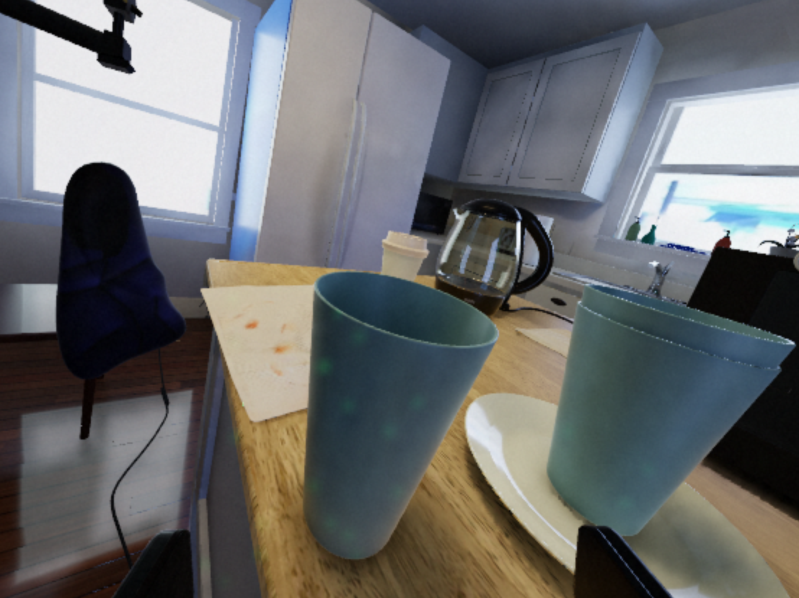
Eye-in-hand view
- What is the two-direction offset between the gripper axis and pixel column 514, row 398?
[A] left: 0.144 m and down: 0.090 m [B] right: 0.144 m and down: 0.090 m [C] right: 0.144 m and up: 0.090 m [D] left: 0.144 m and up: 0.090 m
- B
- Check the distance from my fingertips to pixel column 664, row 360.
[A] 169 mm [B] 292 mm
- A
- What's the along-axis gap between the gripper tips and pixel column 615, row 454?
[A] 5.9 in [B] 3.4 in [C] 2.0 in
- B
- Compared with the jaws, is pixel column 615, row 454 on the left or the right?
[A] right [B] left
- A
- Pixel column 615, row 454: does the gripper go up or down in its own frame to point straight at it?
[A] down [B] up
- A
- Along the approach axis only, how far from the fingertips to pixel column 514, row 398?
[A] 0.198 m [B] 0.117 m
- A
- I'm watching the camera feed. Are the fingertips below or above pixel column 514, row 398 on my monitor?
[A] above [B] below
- B
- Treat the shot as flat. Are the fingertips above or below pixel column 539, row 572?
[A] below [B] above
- B
